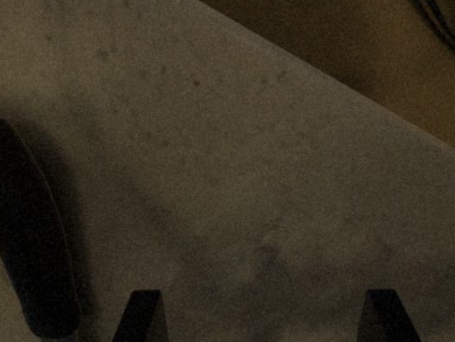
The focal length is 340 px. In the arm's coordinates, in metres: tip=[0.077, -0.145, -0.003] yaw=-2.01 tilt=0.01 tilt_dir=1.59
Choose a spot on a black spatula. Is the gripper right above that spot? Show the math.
Black spatula: pixel (19, 199)
Spot straight below the gripper: (259, 187)
Offset right in the picture ≈ -0.094 m
Offset up in the picture ≈ 0.005 m, after correcting for the viewing angle (in raw pixels, the point is below the landing spot)
Picture right, in the arm's axes = (cos(yaw), sin(yaw)) = (cos(-2.01), sin(-2.01)) = (-0.425, -0.905)
Picture up, in the arm's axes = (-sin(yaw), cos(yaw)) = (0.905, -0.425)
Move = offset right × picture right + offset up × picture up = -0.094 × (-0.425, -0.905) + 0.005 × (0.905, -0.425) = (0.044, 0.083) m
Goal = tip + move = (0.077, -0.145) + (0.044, 0.083) = (0.121, -0.062) m
Length of the move = √(0.044² + 0.083²) = 0.094 m
Lined up (within 0.02 m)? 0.094 ≥ 0.02, so no
